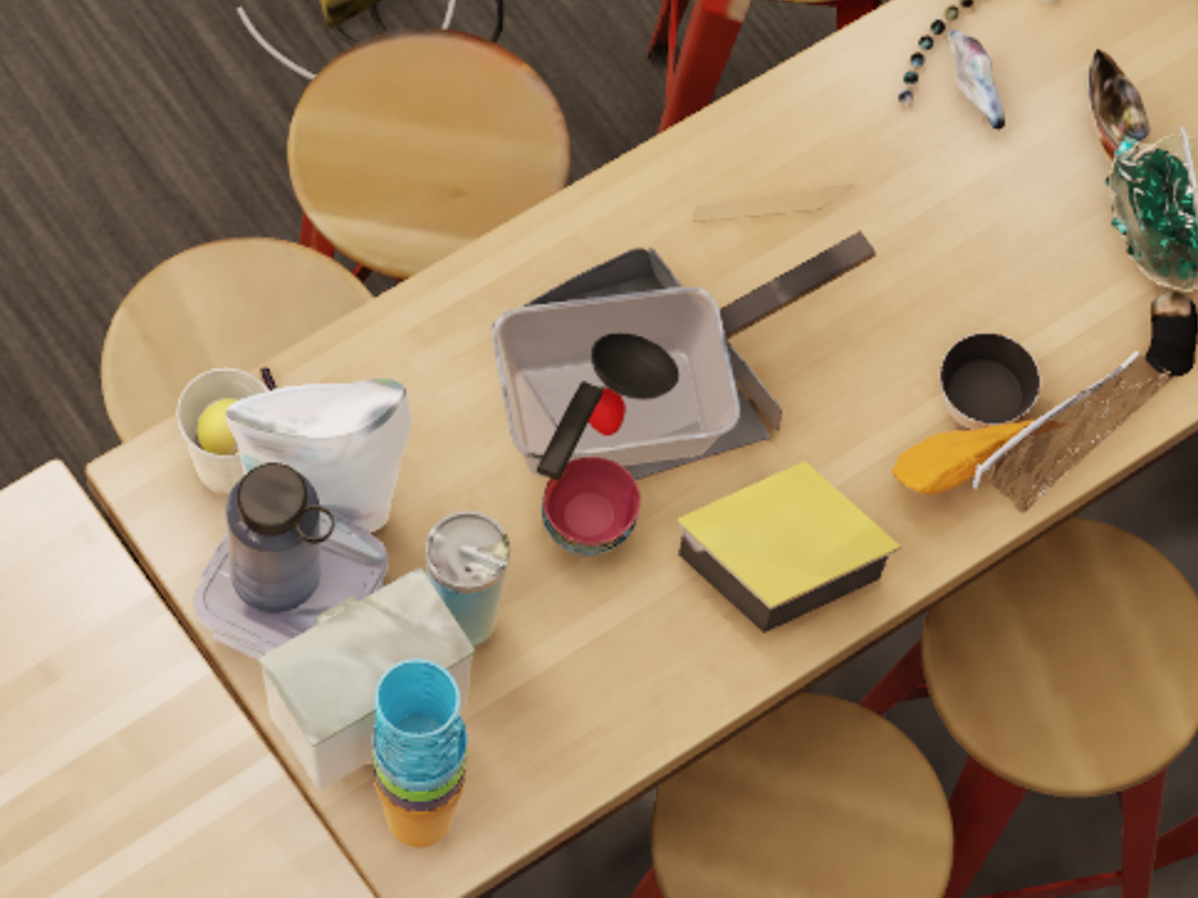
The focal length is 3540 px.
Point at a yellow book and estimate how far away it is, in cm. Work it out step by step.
Pixel: (778, 533)
Edge pixels: (762, 480), (814, 591)
Size in the image = √((814 - 762)² + (591 - 480)²) = 123 px
True size ≈ 13.0 cm
Distance = focal length · true size / size in the image = 3540 · 13.0 / 123 = 374.1 cm
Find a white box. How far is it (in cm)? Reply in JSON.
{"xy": [340, 745], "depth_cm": 337.6}
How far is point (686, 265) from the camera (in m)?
3.813
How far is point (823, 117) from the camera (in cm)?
390.6
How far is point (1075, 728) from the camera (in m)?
3.954
